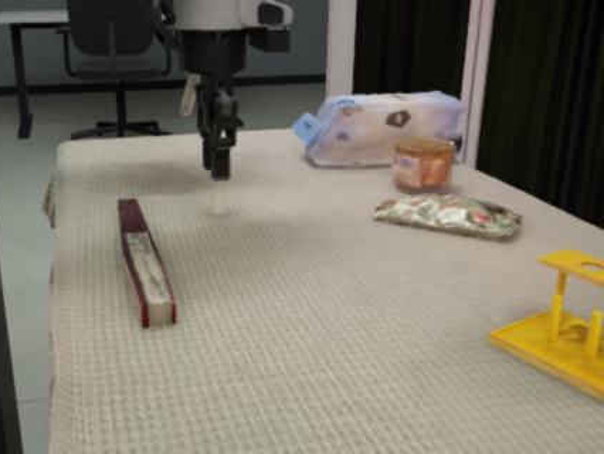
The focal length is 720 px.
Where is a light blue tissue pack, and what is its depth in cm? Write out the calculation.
Pixel: (435, 115)
Edge pixels: (295, 133), (460, 125)
Size in pixels = √((460 - 295)² + (133 - 125)²) = 165 px
True size ≈ 25.3 cm
Distance from the camera = focal length × true size / size in pixels = 720 × 25.3 / 165 = 110.4 cm
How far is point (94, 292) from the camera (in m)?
0.681
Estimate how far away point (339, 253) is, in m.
0.773
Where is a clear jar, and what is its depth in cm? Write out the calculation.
Pixel: (433, 173)
Edge pixels: (392, 172), (452, 175)
Size in pixels = √((452 - 392)² + (175 - 172)²) = 60 px
True size ≈ 7.8 cm
Distance from the camera = focal length × true size / size in pixels = 720 × 7.8 / 60 = 93.6 cm
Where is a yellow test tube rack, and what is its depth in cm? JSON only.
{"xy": [560, 346], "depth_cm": 56.8}
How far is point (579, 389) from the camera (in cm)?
52.4
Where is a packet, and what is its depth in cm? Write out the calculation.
Pixel: (470, 210)
Edge pixels: (383, 201), (520, 223)
Size in pixels = √((520 - 383)² + (223 - 201)²) = 139 px
True size ≈ 16.4 cm
Distance from the camera = focal length × true size / size in pixels = 720 × 16.4 / 139 = 84.9 cm
